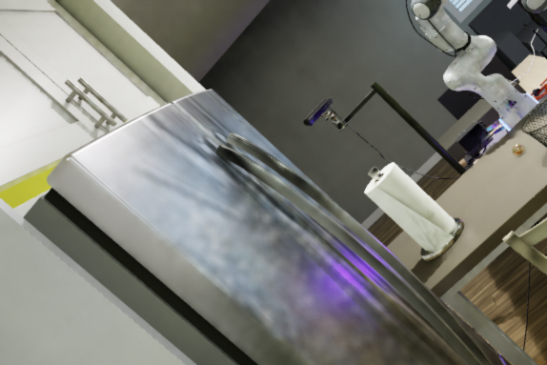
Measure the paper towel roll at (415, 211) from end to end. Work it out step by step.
Actual size ≈ 29.4 cm
Edge pixels: (380, 178), (447, 242)
Size in the image = √((447 − 380)² + (242 − 178)²) = 93 px
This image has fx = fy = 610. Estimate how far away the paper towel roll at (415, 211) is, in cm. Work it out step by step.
Distance from the camera = focal length × actual size / size in the image = 610 × 29.4 / 93 = 192.8 cm
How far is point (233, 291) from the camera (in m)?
0.903
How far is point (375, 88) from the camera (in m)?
2.720
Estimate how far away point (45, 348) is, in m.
0.906
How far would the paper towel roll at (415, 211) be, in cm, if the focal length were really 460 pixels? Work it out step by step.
Distance from the camera = focal length × actual size / size in the image = 460 × 29.4 / 93 = 145.4 cm
